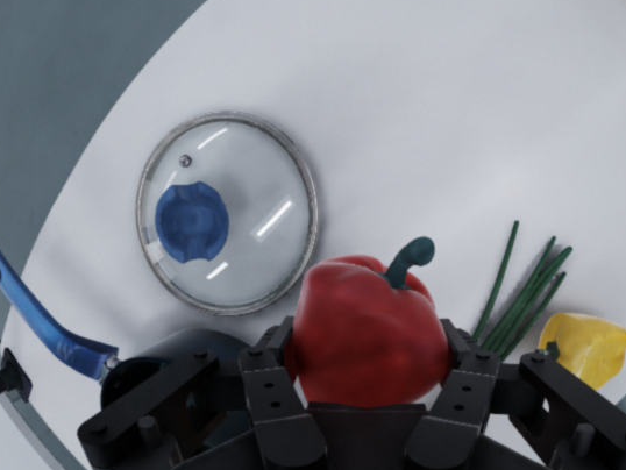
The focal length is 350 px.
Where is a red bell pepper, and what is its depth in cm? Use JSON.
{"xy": [356, 330], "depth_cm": 11.1}
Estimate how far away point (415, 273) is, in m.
0.277
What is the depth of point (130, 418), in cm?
6.3
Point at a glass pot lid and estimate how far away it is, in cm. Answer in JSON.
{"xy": [227, 173], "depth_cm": 24.9}
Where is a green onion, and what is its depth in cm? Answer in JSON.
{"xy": [491, 342], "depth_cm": 26.8}
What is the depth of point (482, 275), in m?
0.276
